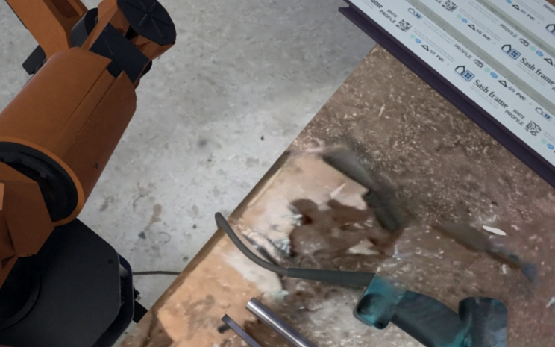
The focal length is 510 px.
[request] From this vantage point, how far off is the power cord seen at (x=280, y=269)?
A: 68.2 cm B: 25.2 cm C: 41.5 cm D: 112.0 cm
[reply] A
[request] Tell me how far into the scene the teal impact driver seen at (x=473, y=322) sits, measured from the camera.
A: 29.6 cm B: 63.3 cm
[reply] B
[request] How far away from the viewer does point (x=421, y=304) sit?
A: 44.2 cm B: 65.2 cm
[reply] B
